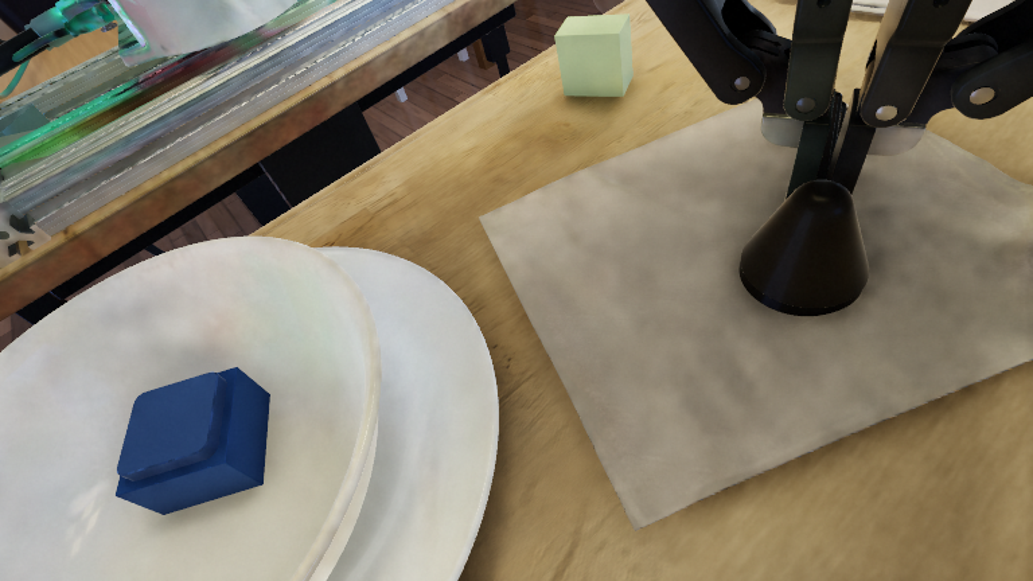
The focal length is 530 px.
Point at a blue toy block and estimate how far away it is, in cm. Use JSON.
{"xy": [193, 441], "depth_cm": 14.6}
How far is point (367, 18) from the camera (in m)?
0.471
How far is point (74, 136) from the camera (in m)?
0.433
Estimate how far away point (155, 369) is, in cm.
18.1
